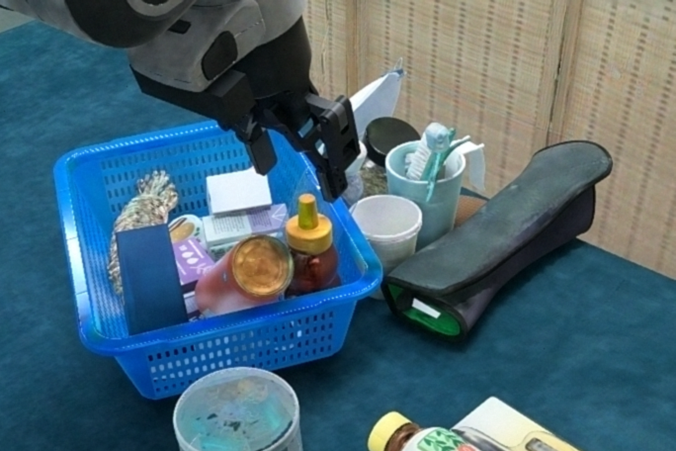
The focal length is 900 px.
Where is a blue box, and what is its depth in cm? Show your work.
Pixel: (148, 309)
Opposite edges: (121, 284), (178, 272)
Size in pixels = √((178 − 121)² + (284 − 272)²) = 58 px
Real size ≈ 5.3 cm
Depth = focal length × real size / size in pixels = 900 × 5.3 / 58 = 82.2 cm
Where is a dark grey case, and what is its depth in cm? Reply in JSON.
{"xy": [456, 266], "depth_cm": 85.0}
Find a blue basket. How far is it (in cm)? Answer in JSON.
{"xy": [82, 253], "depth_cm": 83.5}
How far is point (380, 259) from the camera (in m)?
0.878
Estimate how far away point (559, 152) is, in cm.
95.5
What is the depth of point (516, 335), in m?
0.865
